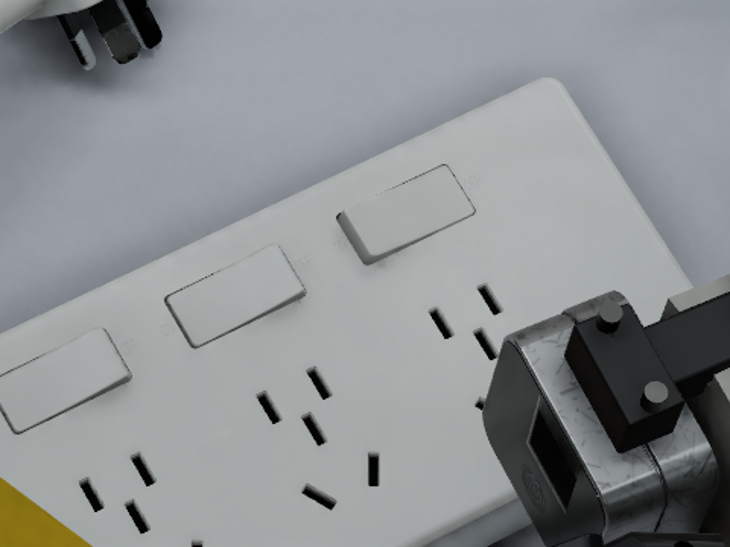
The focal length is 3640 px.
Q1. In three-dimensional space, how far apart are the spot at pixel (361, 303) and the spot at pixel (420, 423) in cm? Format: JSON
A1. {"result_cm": 3.1}

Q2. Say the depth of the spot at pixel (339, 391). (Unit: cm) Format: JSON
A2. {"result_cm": 79.7}

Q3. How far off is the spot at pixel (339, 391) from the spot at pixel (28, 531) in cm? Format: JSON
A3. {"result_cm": 23.9}

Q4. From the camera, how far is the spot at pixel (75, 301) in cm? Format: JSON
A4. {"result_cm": 80.0}

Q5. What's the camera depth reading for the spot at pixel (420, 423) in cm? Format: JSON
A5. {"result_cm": 79.6}

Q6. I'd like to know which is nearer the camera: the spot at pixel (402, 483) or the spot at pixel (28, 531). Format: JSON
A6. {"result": "spot at pixel (28, 531)"}

